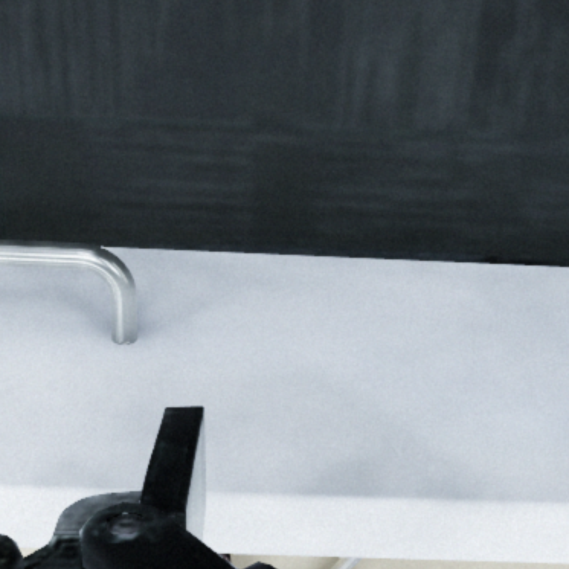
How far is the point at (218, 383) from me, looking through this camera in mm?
238 mm
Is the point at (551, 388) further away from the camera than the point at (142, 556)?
yes
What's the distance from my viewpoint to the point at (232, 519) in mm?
198 mm
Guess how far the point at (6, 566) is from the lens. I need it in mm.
104 mm
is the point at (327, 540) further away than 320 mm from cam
no
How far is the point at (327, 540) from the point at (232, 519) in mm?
23 mm
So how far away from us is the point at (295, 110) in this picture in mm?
843 mm
